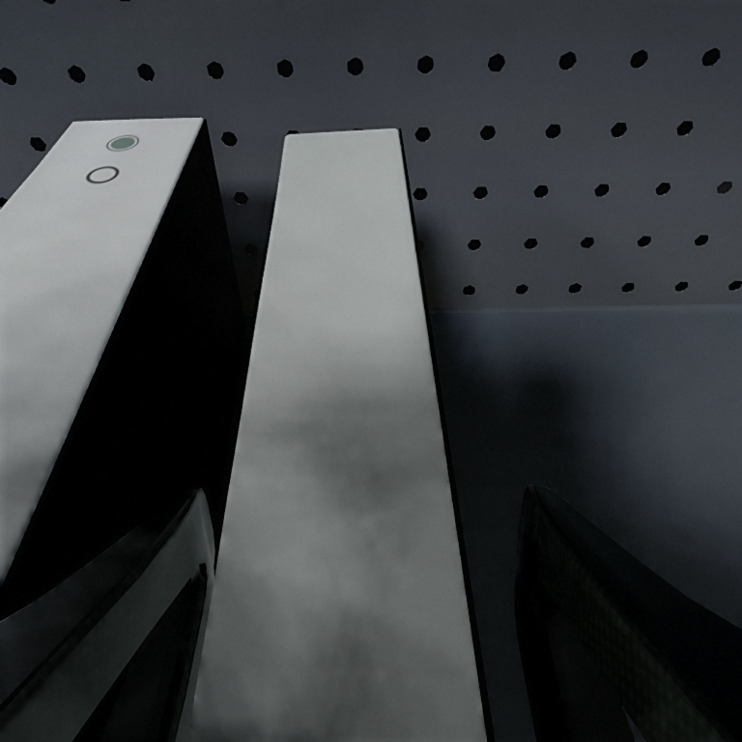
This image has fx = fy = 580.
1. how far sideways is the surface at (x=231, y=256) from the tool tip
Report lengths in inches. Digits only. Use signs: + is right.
-1.9
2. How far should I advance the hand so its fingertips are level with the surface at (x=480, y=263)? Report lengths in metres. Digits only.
0.184
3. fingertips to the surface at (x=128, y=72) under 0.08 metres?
No
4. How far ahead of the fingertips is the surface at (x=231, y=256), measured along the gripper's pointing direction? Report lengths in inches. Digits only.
5.2
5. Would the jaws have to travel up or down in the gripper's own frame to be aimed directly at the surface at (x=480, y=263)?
down
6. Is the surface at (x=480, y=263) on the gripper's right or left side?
right
